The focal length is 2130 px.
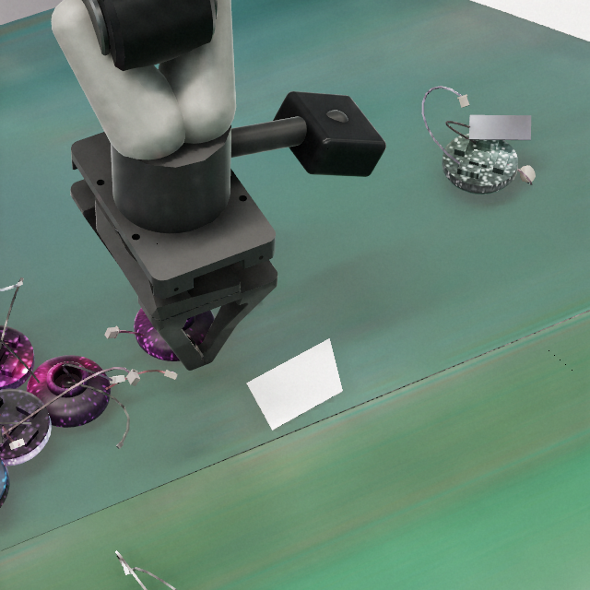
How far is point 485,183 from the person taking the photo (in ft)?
3.83

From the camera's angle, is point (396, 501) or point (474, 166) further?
point (474, 166)

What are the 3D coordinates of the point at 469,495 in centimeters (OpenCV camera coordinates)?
(8.6, 9.9, 104.6)

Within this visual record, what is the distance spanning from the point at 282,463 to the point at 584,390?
6.41 inches

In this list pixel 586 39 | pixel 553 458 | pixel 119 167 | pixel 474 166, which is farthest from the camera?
pixel 586 39

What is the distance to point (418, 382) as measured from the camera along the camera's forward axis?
1093 millimetres

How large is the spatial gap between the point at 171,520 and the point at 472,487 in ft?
0.49

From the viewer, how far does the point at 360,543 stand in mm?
1026

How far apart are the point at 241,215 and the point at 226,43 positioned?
0.288 ft

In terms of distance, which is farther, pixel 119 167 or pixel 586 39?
pixel 586 39

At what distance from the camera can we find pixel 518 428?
1075mm

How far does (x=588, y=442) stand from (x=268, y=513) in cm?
16.7

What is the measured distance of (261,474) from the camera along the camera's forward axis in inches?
41.39

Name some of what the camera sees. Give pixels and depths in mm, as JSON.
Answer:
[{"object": "small white card", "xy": [317, 371], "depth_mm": 1093}]

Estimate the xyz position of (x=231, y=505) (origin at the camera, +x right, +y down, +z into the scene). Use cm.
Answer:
(-3.1, 10.3, 103.8)

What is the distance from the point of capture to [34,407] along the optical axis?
1.05 metres

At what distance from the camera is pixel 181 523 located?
1.03 meters

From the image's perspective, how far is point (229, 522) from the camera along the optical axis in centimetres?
103.2
